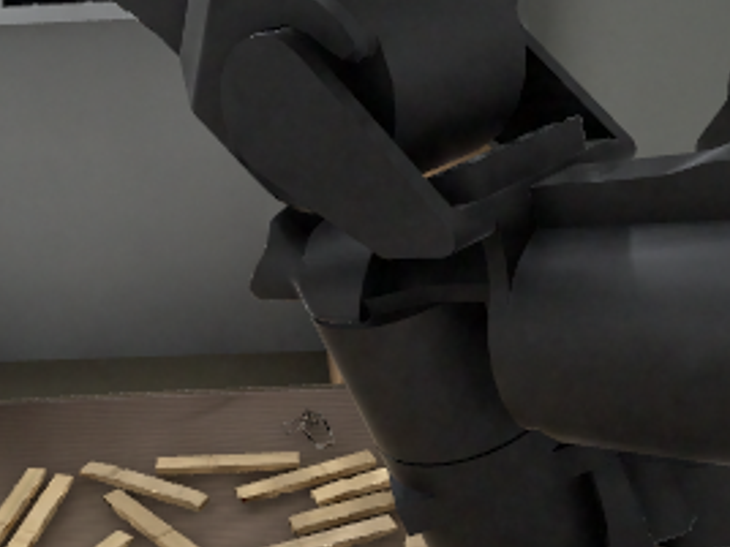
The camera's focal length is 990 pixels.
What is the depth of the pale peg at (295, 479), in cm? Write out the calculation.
Actual size ≈ 7.6 cm
Endpoints: (237, 497), (375, 457)
Size in pixels = sqrt((375 - 237)^2 + (497 - 457)^2) = 144 px
Depth = focal length * actual size / size in pixels = 990 * 7.6 / 144 = 52.2 cm
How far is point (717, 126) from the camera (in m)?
0.606
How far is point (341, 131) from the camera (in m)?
0.221
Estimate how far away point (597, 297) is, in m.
0.204
